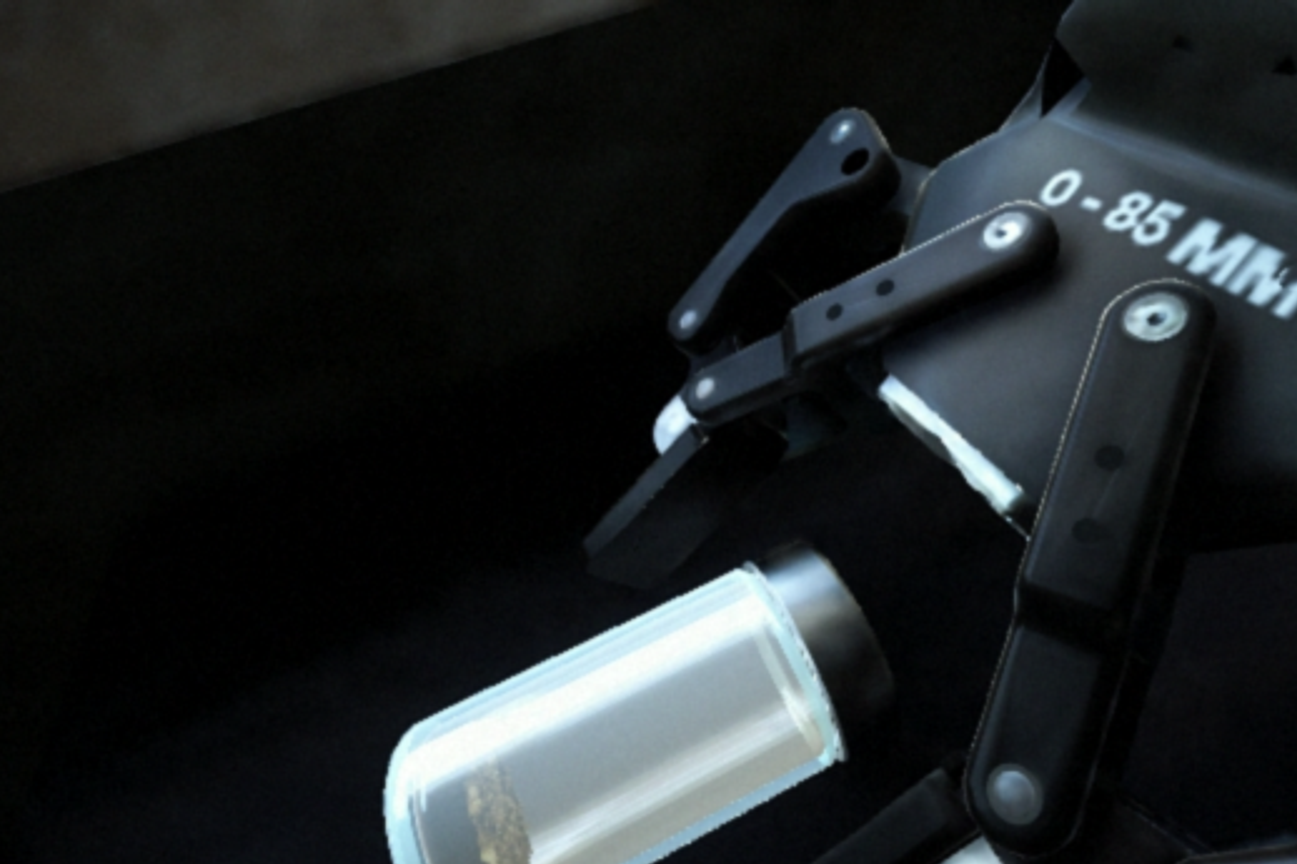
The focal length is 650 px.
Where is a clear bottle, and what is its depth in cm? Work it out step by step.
Pixel: (707, 717)
Edges: (393, 862), (807, 663)
Size in pixels = sqrt((807 - 393)^2 + (862 - 663)^2) = 459 px
True size ≈ 7.6 cm
Depth = focal length * true size / size in pixels = 650 * 7.6 / 459 = 10.8 cm
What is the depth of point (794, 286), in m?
0.141
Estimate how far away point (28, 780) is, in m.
0.310
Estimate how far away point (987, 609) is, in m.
0.162
